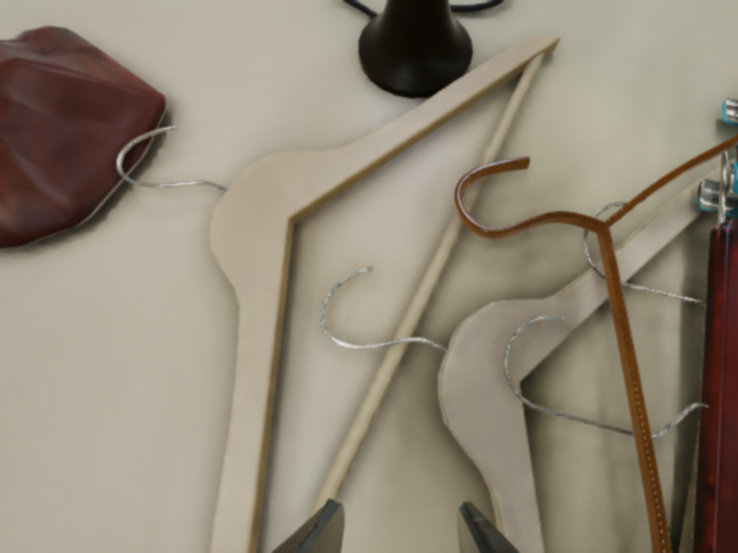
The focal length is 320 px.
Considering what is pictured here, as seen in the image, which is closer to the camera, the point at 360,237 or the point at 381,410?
the point at 381,410

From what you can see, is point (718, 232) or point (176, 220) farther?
point (176, 220)

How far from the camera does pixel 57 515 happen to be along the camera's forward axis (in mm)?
189

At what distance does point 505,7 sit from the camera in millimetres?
265

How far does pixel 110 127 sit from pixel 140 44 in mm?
102

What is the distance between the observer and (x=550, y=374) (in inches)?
7.06

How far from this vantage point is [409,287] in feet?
0.67

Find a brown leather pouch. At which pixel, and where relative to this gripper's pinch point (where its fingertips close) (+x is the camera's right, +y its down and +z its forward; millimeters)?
[26,114], offset (-210, -170, 112)

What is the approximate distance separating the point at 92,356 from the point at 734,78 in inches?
19.65

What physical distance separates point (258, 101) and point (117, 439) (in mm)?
237

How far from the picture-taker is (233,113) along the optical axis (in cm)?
25.6

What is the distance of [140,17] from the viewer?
0.29 m

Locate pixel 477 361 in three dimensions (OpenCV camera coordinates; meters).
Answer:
(0.061, 0.046, 0.169)

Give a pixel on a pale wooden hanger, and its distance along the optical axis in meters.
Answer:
[294, 195], 0.213 meters

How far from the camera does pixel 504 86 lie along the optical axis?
0.24m

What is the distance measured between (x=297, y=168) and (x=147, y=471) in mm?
192

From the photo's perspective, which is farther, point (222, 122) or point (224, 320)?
point (222, 122)

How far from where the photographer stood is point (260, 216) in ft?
0.69

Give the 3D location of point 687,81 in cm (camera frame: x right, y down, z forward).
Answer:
(25.6, -15.6, 22.8)
